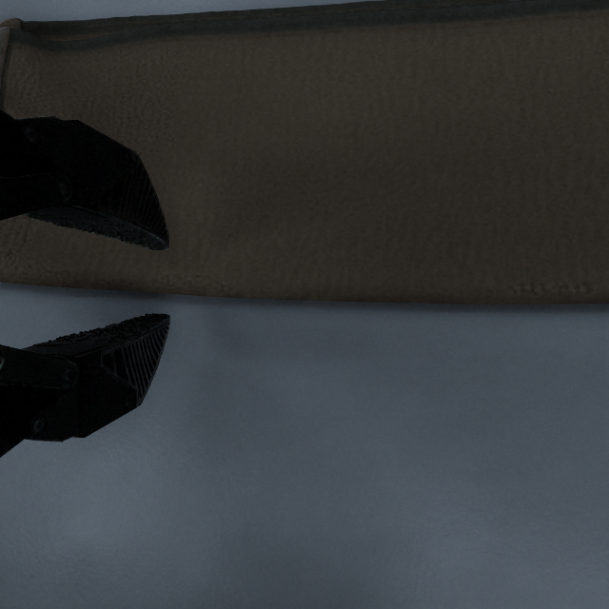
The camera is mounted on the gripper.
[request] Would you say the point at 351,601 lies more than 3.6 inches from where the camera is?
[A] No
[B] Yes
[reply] B
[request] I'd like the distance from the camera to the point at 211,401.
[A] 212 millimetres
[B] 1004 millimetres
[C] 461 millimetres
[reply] A
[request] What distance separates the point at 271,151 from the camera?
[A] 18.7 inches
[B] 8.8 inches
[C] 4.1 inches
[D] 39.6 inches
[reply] B
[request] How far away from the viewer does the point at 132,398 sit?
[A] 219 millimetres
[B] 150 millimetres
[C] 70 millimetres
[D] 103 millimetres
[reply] B
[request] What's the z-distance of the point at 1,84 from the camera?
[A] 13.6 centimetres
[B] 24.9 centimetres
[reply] B
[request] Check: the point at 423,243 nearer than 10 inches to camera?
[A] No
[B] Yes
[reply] B
